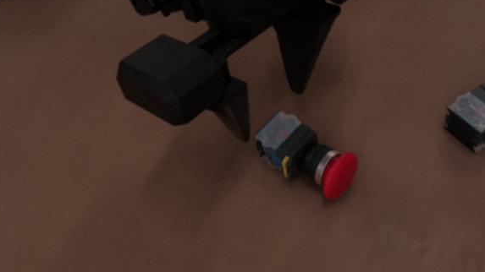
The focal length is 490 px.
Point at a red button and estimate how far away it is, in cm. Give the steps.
Location: (321, 163)
Edges: (260, 128), (349, 184)
Apparent size = sqrt((349 - 260)^2 + (184 - 128)^2) = 105 px
True size ≈ 8.3 cm
Depth = focal length * true size / apparent size = 490 * 8.3 / 105 = 38.7 cm
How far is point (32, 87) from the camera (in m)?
0.511
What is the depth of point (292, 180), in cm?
39.0
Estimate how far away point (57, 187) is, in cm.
42.2
